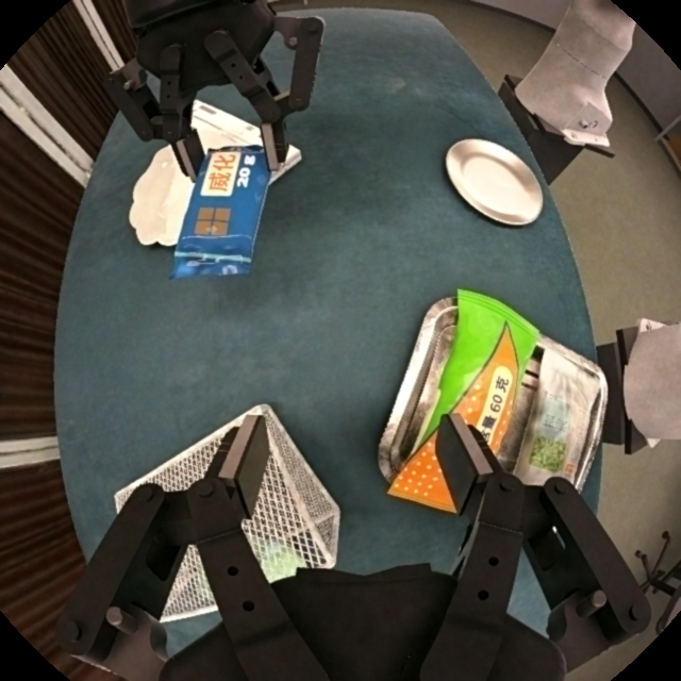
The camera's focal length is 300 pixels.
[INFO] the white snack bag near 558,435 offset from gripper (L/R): right: 20.0 cm
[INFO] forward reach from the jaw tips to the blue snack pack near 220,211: 8.6 cm
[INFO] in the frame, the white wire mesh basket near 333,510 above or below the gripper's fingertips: below
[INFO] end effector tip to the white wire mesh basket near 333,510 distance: 17.6 cm
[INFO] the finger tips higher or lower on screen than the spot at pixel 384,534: higher
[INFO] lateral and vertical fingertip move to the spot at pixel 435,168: right: 11.0 cm / up: 16.0 cm
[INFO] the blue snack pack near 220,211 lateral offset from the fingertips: left: 8.0 cm
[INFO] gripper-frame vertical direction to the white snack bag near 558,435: down
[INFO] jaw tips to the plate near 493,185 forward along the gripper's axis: 25.7 cm
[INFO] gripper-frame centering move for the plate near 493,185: right: 18.5 cm / up: 14.7 cm
